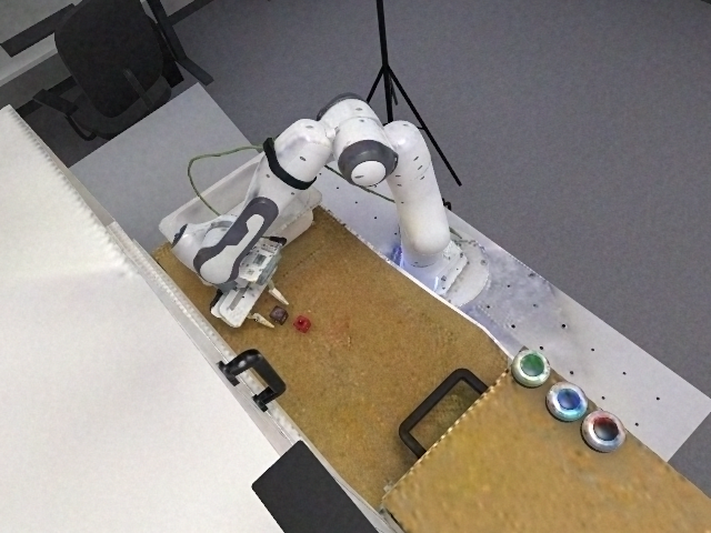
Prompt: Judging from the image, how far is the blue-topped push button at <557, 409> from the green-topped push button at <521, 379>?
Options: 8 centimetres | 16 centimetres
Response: 8 centimetres

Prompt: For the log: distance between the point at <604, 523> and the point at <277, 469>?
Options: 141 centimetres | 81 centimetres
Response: 81 centimetres

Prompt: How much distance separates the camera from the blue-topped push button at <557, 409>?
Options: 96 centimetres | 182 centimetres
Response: 96 centimetres

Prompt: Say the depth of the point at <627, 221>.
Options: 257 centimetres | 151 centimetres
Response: 257 centimetres

